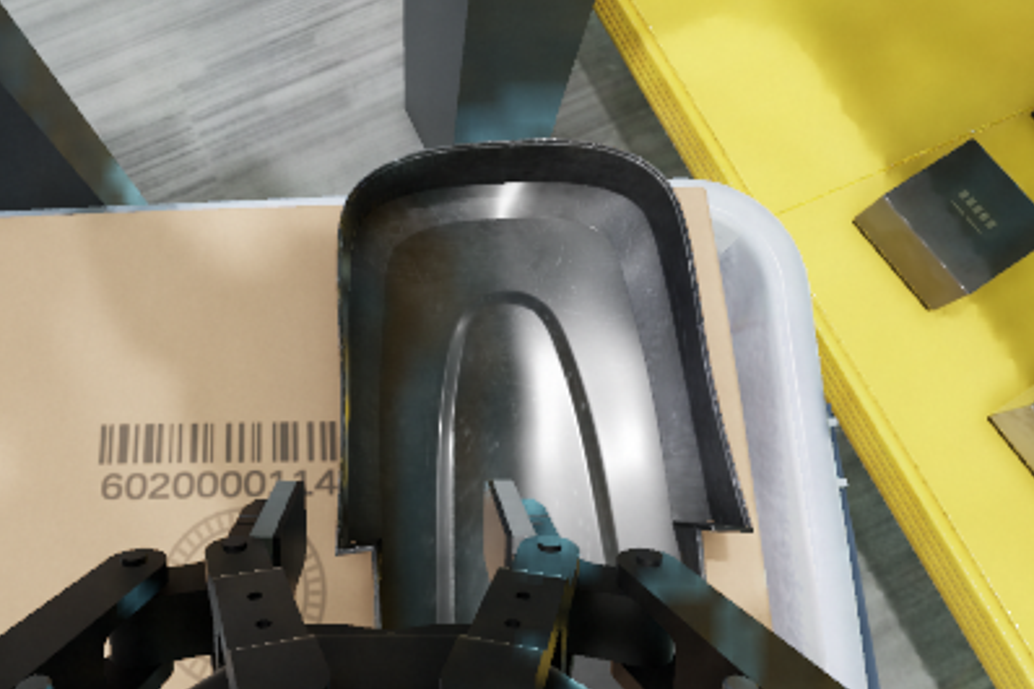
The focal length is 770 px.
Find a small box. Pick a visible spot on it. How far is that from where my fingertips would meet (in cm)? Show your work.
Where the fingertips would meet: pixel (395, 522), depth ≈ 19.6 cm
Small box: pixel (944, 253), depth ≈ 67.0 cm
Ahead = object depth - fingertip depth = 67.0 - 19.6 = 47.4 cm
Right of the fingertips ≈ 47.4 cm
Down from the fingertips ≈ -12.9 cm
Straight-line distance = sqrt(ahead^2 + right^2 + down^2) = sqrt(47.4^2 + 47.4^2 + (-12.9)^2) = 68.3 cm
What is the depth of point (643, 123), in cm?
102.6
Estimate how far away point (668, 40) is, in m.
0.793
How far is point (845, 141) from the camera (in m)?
0.763
